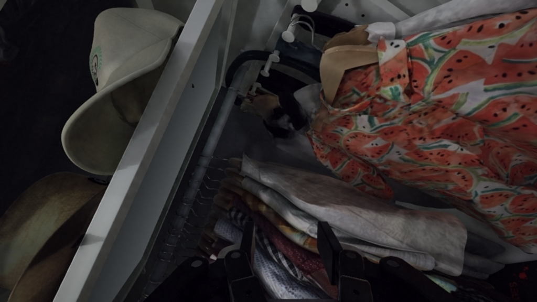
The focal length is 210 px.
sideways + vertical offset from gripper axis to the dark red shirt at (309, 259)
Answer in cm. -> The sideways and vertical offset from the gripper's axis to the dark red shirt at (309, 259) is 5 centimeters to the right and 14 centimeters down.
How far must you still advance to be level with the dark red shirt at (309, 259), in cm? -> 16 centimeters along the approach axis.
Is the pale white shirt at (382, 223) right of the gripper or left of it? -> Confirmed: right.
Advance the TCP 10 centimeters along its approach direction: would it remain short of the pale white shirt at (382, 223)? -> yes
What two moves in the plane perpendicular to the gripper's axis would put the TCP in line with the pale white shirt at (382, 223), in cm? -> Move 18 centimeters to the right and 9 centimeters down.
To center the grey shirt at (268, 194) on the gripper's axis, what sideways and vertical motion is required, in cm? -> The alignment correction needed for the grey shirt at (268, 194) in the end effector's frame is 1 centimeter to the left and 6 centimeters down.
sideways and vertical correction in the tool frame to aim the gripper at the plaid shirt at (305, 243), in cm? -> The sideways and vertical offset from the gripper's axis to the plaid shirt at (305, 243) is 5 centimeters to the right and 12 centimeters down.
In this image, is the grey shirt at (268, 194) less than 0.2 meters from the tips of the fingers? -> no
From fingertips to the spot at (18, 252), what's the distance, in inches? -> Estimated at 15 inches.
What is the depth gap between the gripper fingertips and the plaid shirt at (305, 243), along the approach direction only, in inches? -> Approx. 7 inches.
